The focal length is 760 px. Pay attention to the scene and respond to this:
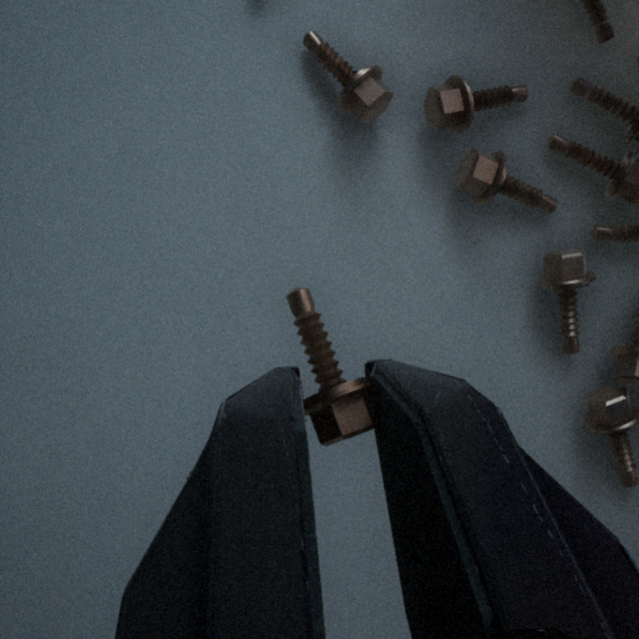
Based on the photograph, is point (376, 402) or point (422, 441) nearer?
point (422, 441)

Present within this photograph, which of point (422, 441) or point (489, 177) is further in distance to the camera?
point (489, 177)

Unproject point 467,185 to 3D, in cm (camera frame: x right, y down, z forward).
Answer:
(2.8, -2.6, 14.4)

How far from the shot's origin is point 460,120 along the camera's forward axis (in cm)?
14.4

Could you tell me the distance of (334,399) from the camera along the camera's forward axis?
0.305 ft

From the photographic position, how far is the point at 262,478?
2.51 inches

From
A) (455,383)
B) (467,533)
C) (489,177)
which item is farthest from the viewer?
(489,177)

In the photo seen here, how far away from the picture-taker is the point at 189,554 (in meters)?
0.065

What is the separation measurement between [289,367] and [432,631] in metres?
0.040

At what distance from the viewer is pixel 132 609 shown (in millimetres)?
60

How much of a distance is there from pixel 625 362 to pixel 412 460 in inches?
3.47

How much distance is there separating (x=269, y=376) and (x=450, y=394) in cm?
2.6

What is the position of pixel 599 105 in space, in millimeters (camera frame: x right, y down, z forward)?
(55, -42, 148)

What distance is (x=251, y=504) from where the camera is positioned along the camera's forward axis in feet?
0.201

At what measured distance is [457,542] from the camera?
0.058 meters

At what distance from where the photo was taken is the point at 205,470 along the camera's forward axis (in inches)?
2.93

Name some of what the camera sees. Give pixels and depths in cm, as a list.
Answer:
- brown screw (339, 410): 9.4 cm
